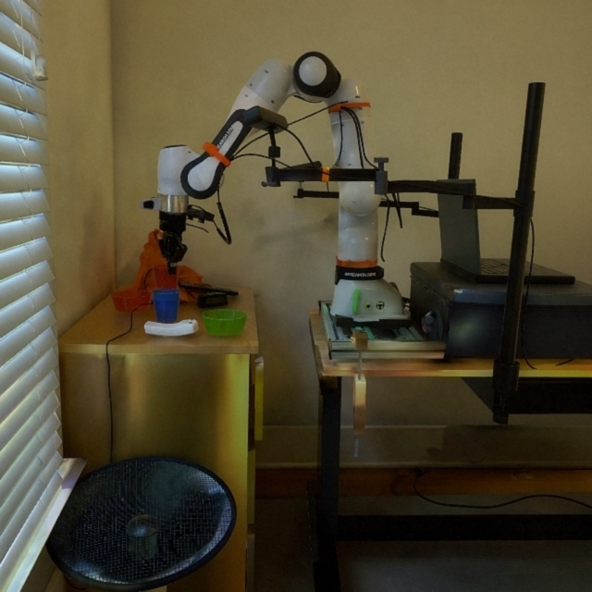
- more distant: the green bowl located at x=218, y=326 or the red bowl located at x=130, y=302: red bowl
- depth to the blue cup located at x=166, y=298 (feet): 5.1
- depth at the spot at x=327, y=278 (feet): 7.4
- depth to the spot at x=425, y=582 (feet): 5.6
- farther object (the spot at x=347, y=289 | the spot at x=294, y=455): spot at x=294, y=455
